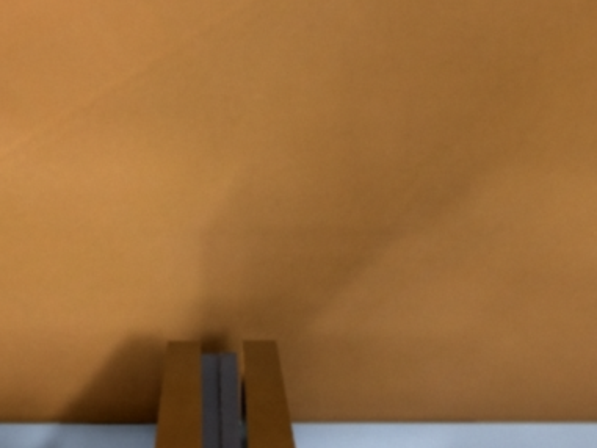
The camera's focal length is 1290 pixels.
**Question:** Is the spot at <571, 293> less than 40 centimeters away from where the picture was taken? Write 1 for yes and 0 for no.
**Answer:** 1

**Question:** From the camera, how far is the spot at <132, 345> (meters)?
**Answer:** The camera is 0.173 meters from the spot at <132, 345>.

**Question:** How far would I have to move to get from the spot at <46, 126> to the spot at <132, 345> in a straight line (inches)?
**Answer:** The distance is about 1.4 inches.

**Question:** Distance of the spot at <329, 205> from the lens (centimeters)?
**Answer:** 16.3 centimeters or so.

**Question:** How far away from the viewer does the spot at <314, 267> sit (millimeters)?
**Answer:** Roughly 168 millimeters from the viewpoint.

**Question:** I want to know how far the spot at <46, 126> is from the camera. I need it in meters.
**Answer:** 0.154 meters.

